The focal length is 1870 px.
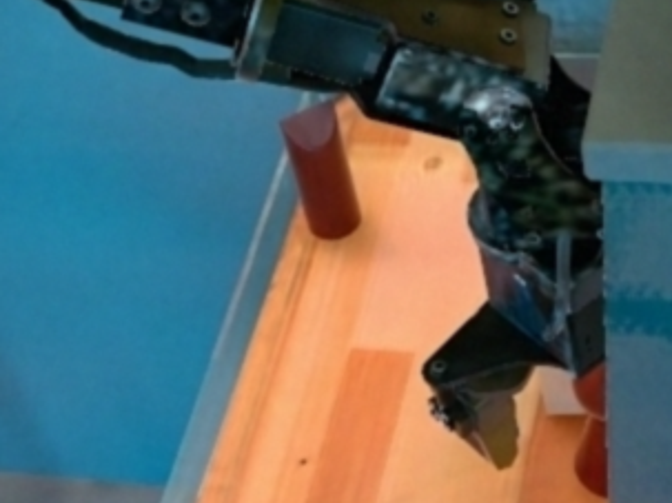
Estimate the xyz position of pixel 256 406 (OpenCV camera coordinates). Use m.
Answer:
(-0.036, 0.070, 0.845)

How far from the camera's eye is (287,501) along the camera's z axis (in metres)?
0.81

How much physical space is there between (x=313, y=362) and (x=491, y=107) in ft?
1.04

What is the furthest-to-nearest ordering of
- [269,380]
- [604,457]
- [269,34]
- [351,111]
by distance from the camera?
[351,111]
[269,380]
[604,457]
[269,34]

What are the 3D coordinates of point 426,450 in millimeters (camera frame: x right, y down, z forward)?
(39, 87, 811)

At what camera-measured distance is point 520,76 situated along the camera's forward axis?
0.55 meters

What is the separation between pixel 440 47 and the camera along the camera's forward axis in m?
0.55

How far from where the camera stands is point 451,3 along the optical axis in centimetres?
55.9

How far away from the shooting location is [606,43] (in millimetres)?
425

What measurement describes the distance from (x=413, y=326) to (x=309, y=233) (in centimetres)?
8.3

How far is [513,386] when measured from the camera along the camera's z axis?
63.7 centimetres

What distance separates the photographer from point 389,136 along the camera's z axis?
94.8 centimetres

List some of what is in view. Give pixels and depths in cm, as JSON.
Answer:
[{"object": "dark red cylinder", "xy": [322, 165], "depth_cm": 86.8}]

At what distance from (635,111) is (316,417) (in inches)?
17.54

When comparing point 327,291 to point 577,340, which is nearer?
point 577,340

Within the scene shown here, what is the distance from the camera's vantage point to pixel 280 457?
823 mm

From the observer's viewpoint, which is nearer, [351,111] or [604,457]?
[604,457]

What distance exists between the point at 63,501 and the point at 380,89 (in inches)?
39.81
